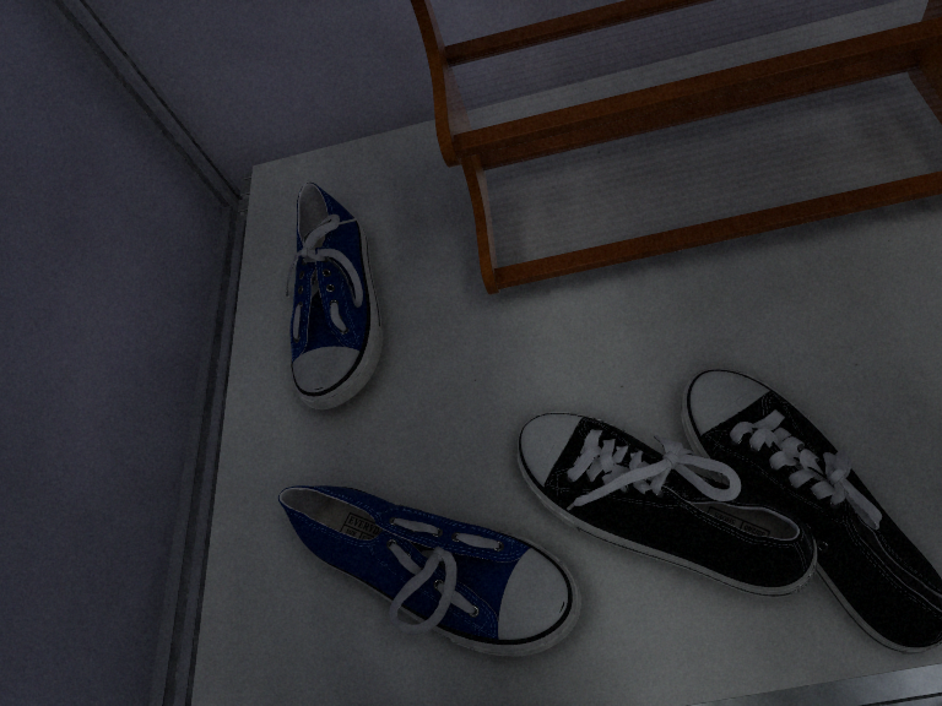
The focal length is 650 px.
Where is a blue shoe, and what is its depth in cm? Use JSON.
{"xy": [336, 265], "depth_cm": 67.4}
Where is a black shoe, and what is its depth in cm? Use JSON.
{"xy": [624, 492], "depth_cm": 49.0}
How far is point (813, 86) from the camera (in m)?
0.688
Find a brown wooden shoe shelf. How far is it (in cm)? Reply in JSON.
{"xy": [534, 113], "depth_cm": 55.4}
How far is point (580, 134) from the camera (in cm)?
71.6
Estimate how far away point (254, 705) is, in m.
0.527
